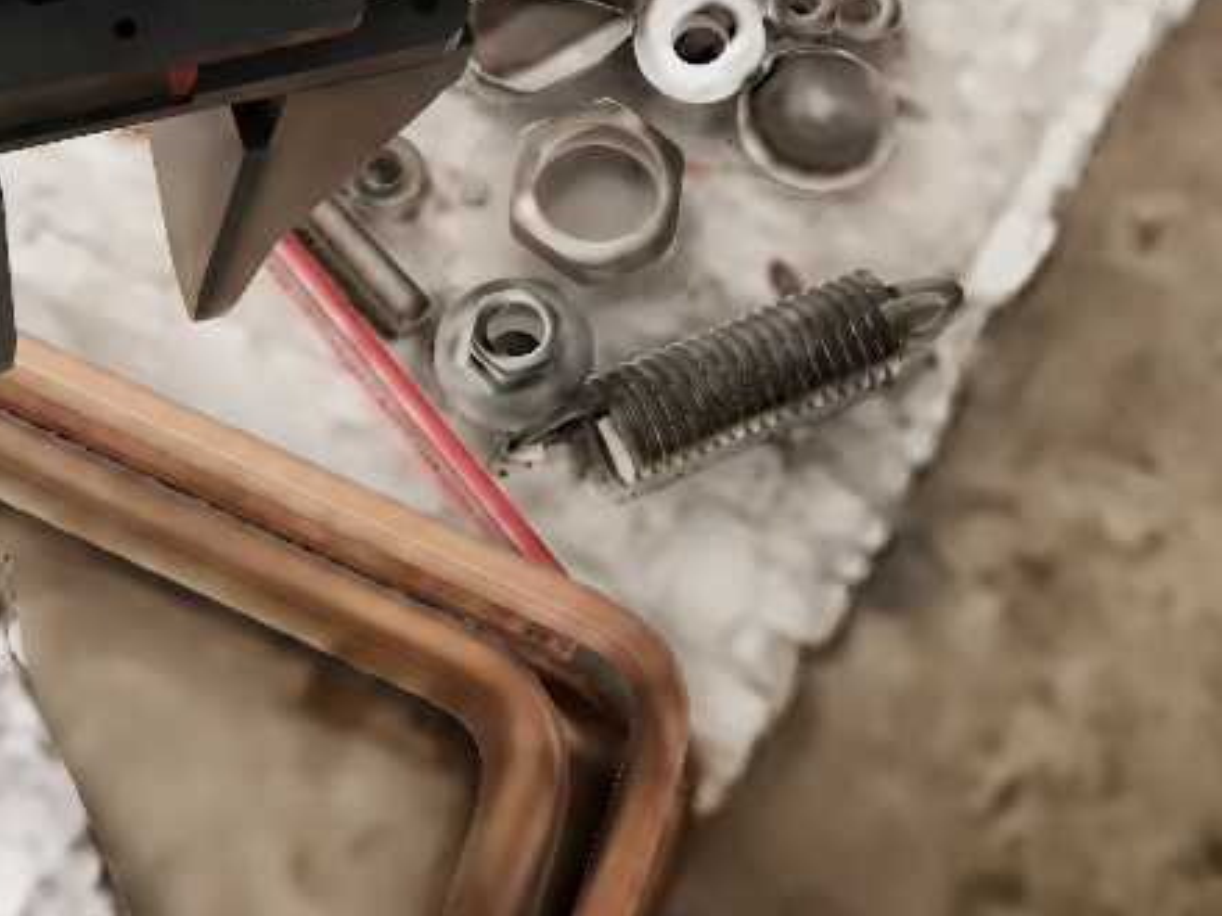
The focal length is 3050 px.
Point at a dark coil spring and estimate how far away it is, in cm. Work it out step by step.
Position in the image: (791, 343)
Edge pixels: (715, 325), (758, 431)
Apparent size = √((758 − 715)² + (431 − 325)²) = 114 px
Physical size ≈ 1.6 cm
Depth = focal length × physical size / apparent size = 3050 × 1.6 / 114 = 42.8 cm
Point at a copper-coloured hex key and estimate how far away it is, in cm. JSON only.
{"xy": [201, 561], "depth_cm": 42.8}
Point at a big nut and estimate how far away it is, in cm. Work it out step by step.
Position in the image: (666, 162)
Edge pixels: (584, 286), (607, 98)
Apparent size = √((607 − 584)² + (286 − 98)²) = 189 px
Physical size ≈ 2.9 cm
Depth = focal length × physical size / apparent size = 3050 × 2.9 / 189 = 46.8 cm
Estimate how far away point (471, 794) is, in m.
0.424
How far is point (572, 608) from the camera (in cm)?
42.0
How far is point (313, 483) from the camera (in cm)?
43.0
